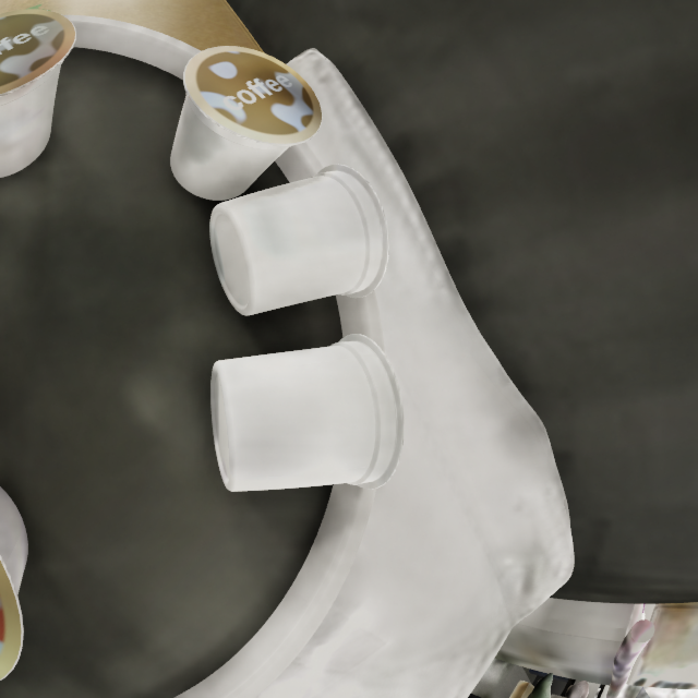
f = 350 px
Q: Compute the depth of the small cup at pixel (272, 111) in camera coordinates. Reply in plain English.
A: The small cup at pixel (272, 111) appears at a camera distance of 0.092 metres.
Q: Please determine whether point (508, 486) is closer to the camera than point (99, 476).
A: no
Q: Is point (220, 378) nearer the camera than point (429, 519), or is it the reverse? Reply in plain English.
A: In the comparison between point (220, 378) and point (429, 519), the closer to the camera is point (220, 378).
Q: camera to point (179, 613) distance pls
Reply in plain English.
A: Looking through the camera, point (179, 613) is about 0.083 metres away.
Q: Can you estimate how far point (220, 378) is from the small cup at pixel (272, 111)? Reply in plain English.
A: Measured in 3D, the distance from the small cup at pixel (272, 111) to point (220, 378) is 0.083 metres.
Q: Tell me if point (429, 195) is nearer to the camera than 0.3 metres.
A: no
